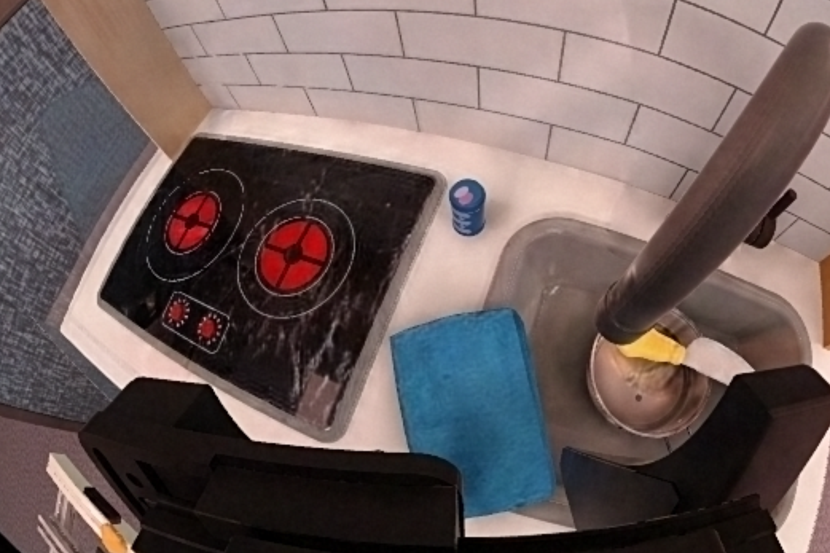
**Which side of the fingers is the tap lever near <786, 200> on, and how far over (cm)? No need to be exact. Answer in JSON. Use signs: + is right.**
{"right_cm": 19}

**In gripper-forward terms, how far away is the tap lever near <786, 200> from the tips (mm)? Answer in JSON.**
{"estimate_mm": 75}

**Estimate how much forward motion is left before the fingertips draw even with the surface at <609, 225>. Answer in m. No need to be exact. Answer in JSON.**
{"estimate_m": 0.14}

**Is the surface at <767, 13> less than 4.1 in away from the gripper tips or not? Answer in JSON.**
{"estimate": false}

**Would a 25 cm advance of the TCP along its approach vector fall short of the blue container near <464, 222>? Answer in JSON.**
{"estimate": false}

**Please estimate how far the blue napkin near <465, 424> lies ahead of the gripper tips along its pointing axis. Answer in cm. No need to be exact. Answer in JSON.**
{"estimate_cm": 4}

